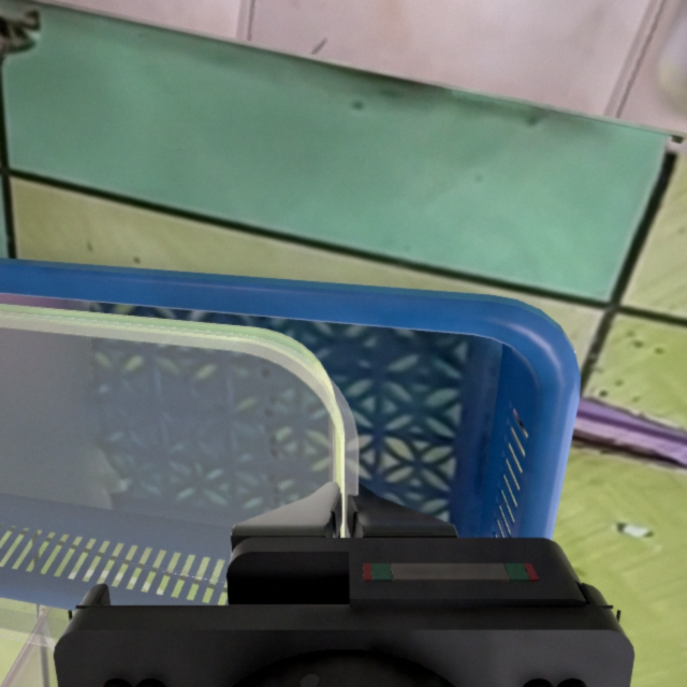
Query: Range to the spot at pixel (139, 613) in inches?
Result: 4.4 inches
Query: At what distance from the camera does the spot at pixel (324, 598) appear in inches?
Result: 5.1 inches
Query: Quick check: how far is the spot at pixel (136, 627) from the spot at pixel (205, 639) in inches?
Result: 0.5 inches
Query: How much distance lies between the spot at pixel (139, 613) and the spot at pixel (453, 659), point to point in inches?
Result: 2.2 inches
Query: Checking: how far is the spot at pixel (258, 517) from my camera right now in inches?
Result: 5.7 inches
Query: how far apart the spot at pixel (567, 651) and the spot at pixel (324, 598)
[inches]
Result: 1.9 inches
